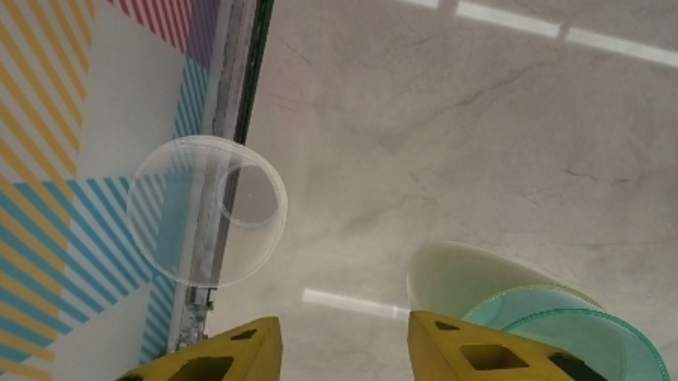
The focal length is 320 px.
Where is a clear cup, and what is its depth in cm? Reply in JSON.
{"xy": [190, 204], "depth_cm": 20.5}
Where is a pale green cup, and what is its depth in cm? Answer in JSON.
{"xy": [449, 267], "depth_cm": 17.1}
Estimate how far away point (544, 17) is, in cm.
22.2
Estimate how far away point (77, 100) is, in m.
0.152
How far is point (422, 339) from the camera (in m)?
0.079
